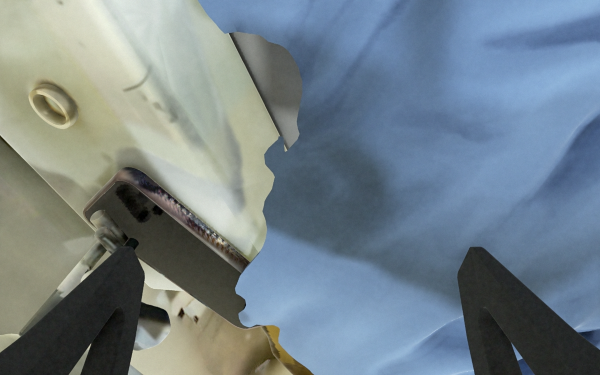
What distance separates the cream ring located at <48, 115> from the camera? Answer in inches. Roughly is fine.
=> 9 in.
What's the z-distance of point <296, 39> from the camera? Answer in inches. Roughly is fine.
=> 7 in.
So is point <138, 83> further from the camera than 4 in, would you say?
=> Yes.
